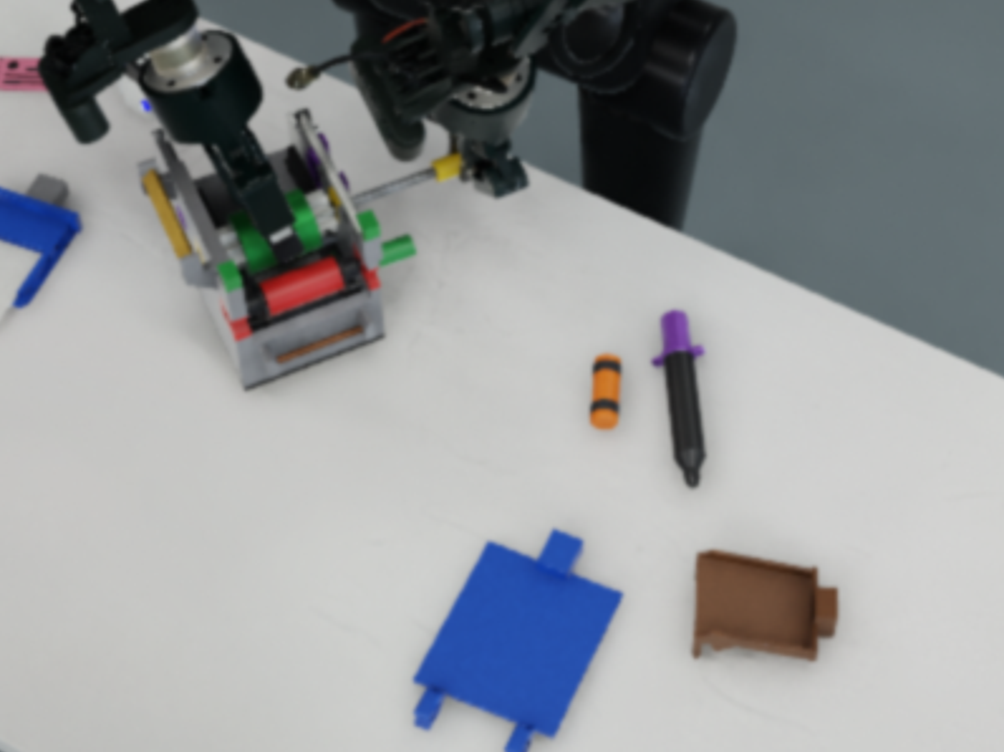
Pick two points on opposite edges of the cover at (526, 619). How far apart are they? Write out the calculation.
Real span: about 14.2 cm
Edges: (482, 711), (568, 535)
Span in pixels = sqrt((568 - 482)^2 + (711 - 535)^2) = 196 px
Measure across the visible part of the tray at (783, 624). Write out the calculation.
Real span: about 9.9 cm
Edges: (696, 604), (837, 607)
Span in pixels = sqrt((837 - 696)^2 + (607 - 604)^2) = 141 px
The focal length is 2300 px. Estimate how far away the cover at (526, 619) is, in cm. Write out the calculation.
Depth = focal length * real span / span in pixels = 2300 * 14.2 / 196 = 166.6 cm
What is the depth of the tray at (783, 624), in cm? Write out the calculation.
Depth = focal length * real span / span in pixels = 2300 * 9.9 / 141 = 161.5 cm
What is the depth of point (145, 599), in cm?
161.6
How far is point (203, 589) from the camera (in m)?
1.624
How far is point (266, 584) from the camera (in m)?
1.631
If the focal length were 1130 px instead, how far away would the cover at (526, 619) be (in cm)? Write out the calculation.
Depth = focal length * real span / span in pixels = 1130 * 14.2 / 196 = 81.9 cm
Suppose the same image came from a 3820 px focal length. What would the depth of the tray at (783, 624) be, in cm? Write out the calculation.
Depth = focal length * real span / span in pixels = 3820 * 9.9 / 141 = 268.2 cm
